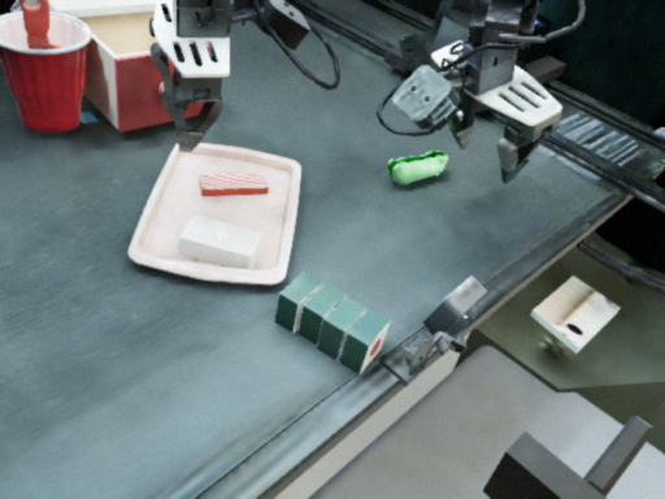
Please give distance of the green sushi slice at 313,313 from the white block at 204,242.
Close to 5 inches.
Please give distance of the surface at 174,363 from the dark green block at 353,350.
Close to 6 inches.
Please give distance of the surface at 47,177 from the surface at 161,89.
Close to 6 inches.
Please give distance of the surface at 305,112 from the surface at 52,406.
Close to 21 inches.
Please give distance of the surface at 227,99 from the surface at 107,477.
Close to 22 inches.
What is the depth value of the surface at 305,112?
Close to 34 inches.
Estimate the camera's range to the white block at 204,242.
23 inches or so.
